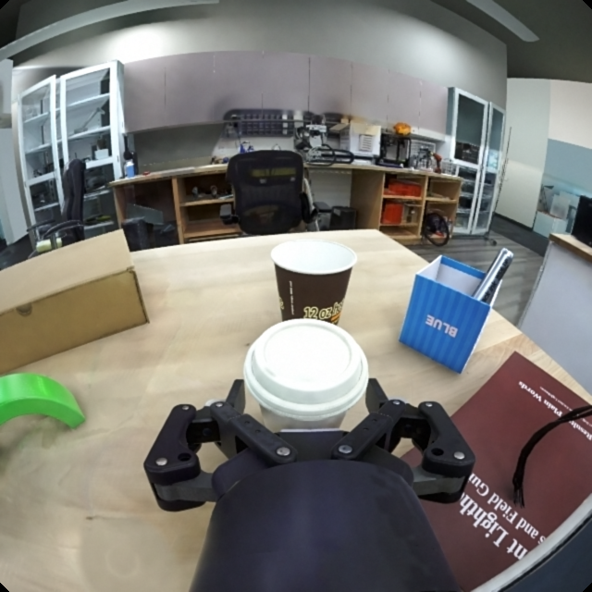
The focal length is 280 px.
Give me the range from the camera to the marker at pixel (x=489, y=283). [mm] Close to 280 millimetres.
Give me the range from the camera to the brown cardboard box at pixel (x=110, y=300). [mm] Close to 308 millimetres.
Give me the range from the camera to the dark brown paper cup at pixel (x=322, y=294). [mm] Close to 269 millimetres.
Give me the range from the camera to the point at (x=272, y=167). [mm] Close to 1565 millimetres.
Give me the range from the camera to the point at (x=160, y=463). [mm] Close to 91 millimetres.
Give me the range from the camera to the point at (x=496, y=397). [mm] Close to 203 millimetres.
